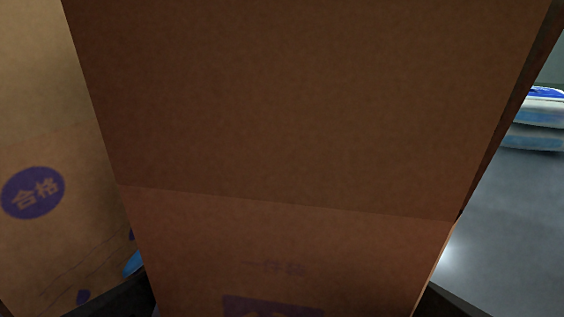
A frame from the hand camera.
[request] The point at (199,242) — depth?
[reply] Approximately 7.3 centimetres.
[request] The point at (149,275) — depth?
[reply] Approximately 8.4 centimetres.
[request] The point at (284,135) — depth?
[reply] Approximately 5.3 centimetres.
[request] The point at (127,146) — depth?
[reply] Approximately 6.0 centimetres.
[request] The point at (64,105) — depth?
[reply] Approximately 9.2 centimetres.
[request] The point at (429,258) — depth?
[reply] Approximately 6.4 centimetres.
